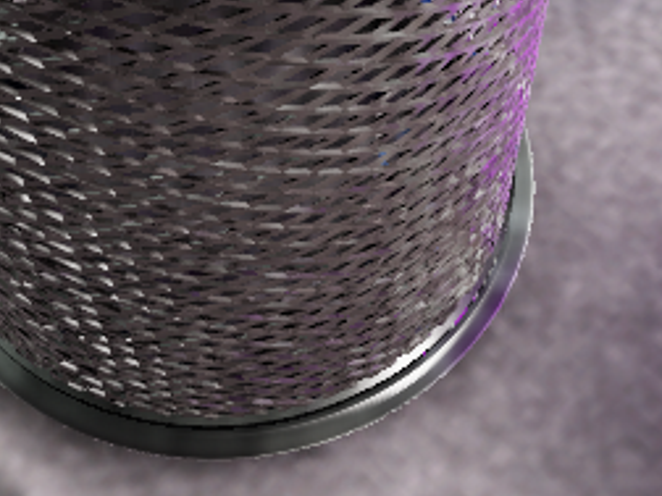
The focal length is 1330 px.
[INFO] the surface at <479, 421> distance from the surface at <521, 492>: 1.1 cm
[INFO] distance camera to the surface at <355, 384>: 17.2 cm
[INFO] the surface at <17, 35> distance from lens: 10.4 cm
